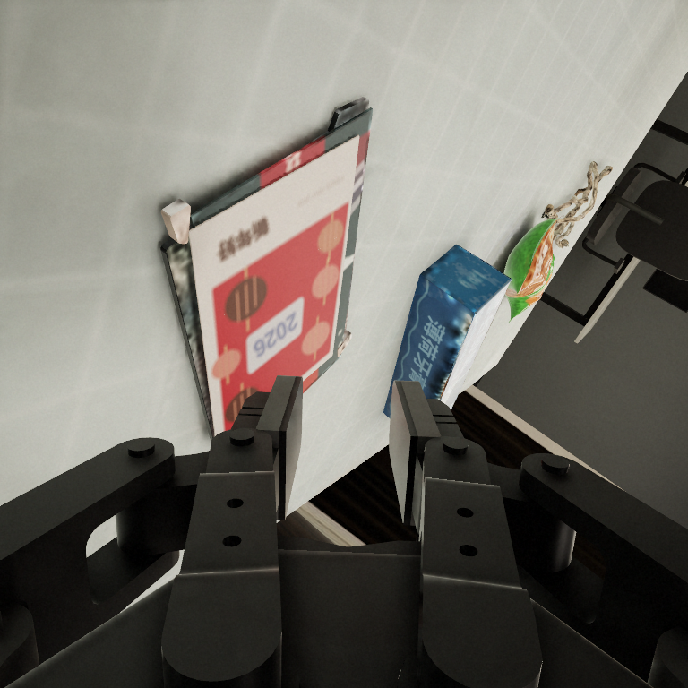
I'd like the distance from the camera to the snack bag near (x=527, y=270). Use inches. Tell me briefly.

About 22.7 in from the camera.

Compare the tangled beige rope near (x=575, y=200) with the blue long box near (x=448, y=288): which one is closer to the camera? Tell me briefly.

The blue long box sits closer.

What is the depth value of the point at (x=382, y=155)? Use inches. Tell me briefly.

The depth is 10.8 in.

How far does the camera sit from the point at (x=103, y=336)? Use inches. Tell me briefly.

It's roughly 7.8 in from the lens.

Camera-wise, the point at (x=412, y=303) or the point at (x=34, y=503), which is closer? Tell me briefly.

Looks like the point at (x=34, y=503).

